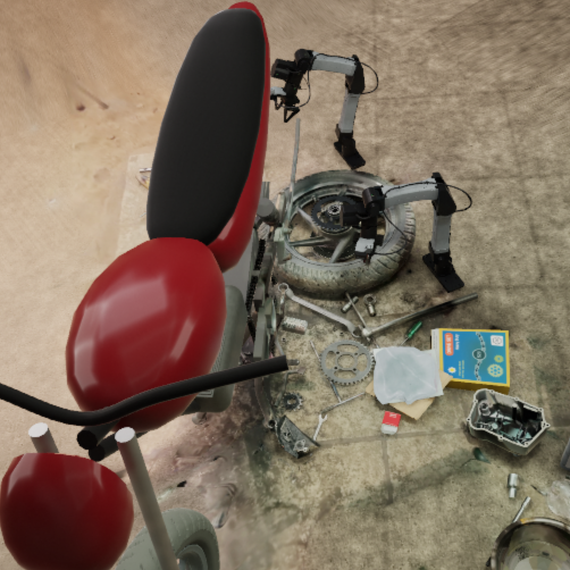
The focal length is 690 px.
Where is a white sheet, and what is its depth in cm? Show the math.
Pixel: (418, 371)
Edges: (373, 375), (434, 375)
Size in pixels = 434 - 373 = 61 px
Actual size: about 20.7 cm
Distance = focal length * actual size / size in pixels = 690 * 20.7 / 61 = 234.1 cm
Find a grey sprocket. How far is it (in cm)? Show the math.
Pixel: (365, 351)
Edges: (321, 369), (370, 355)
Size in pixels = sqrt((370 - 321)^2 + (369 - 355)^2) = 51 px
Actual size: about 18.0 cm
Distance = focal length * actual size / size in pixels = 690 * 18.0 / 51 = 243.5 cm
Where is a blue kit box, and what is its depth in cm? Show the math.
Pixel: (485, 368)
Edges: (437, 360), (508, 362)
Size in pixels = sqrt((508 - 437)^2 + (362 - 360)^2) = 71 px
Actual size: about 23.2 cm
Distance = focal length * actual size / size in pixels = 690 * 23.2 / 71 = 225.5 cm
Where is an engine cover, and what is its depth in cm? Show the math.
Pixel: (513, 425)
Edges: (472, 408), (542, 438)
Size in pixels = sqrt((542 - 472)^2 + (438 - 408)^2) = 76 px
Actual size: about 22.8 cm
Distance = focal length * actual size / size in pixels = 690 * 22.8 / 76 = 207.0 cm
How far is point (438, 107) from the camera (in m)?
3.25
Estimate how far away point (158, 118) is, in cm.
347.0
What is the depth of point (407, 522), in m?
2.04
